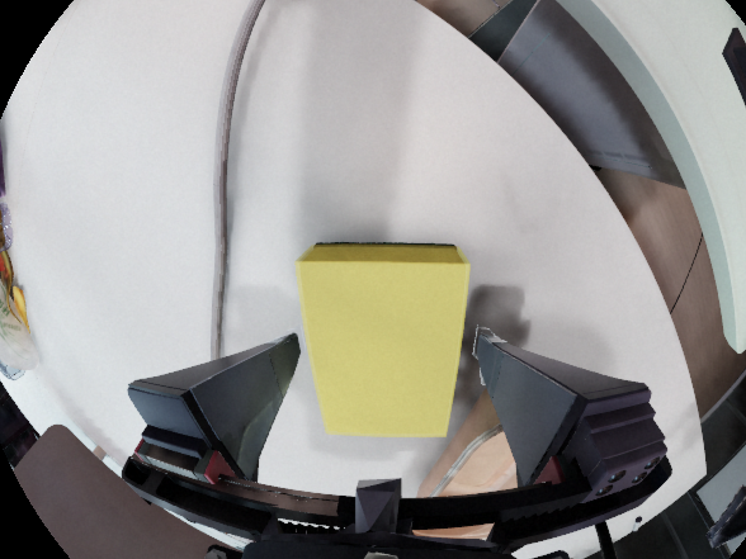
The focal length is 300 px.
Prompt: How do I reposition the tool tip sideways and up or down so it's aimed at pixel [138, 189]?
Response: 15.8 cm left and 8.2 cm up

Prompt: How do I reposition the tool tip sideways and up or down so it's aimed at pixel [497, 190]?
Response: 5.3 cm right and 6.7 cm up

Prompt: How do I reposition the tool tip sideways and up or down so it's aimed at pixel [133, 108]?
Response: 16.1 cm left and 13.6 cm up

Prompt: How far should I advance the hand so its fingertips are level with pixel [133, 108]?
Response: 2.7 cm

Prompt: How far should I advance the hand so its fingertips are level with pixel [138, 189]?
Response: 2.5 cm

